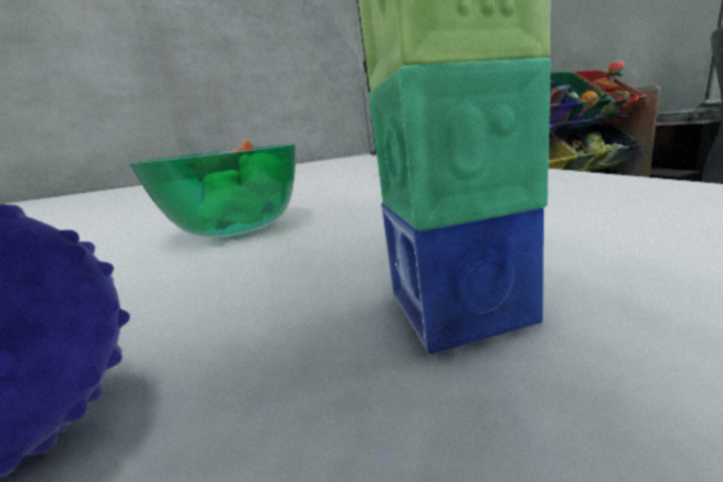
Give me the range from the camera to the green block at (495, 136).

The distance between the camera and the green block at (495, 136) comes out to 11.2 cm.

I'm about to grab the green block at (495, 136). How wide is it?

For the green block at (495, 136), the width is 7.2 cm.

please estimate depth for the green bowl at (190, 183)

The camera is separated from the green bowl at (190, 183) by 26.7 cm.

From this vantage point, how far off is the blue block at (453, 281)?

From the viewpoint of this photo, the blue block at (453, 281) is 12.3 cm away.

